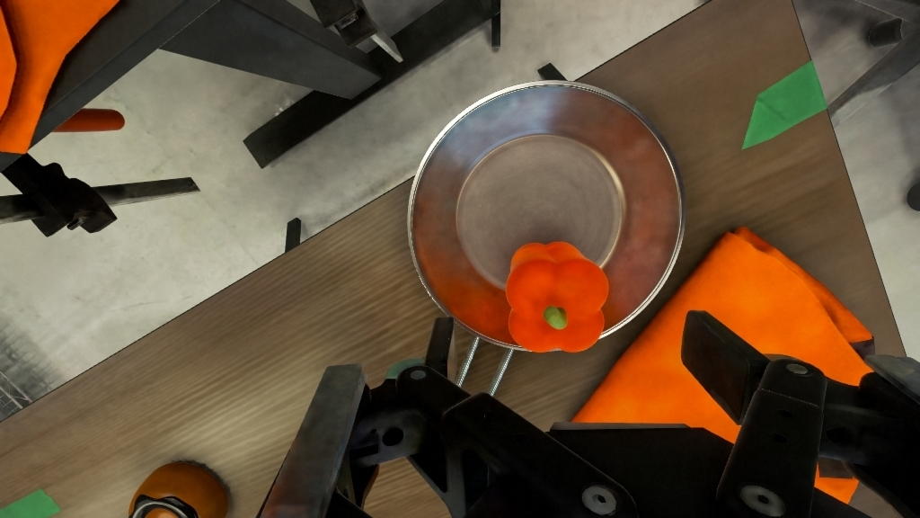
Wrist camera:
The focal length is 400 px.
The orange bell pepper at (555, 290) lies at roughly 17.3 centimeters from the camera.
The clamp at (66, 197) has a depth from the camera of 30.0 centimeters.
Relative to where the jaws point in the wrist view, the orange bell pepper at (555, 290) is 1.0 centimeters up.
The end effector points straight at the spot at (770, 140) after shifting 11.3 centimeters to the right and 7.2 centimeters up.
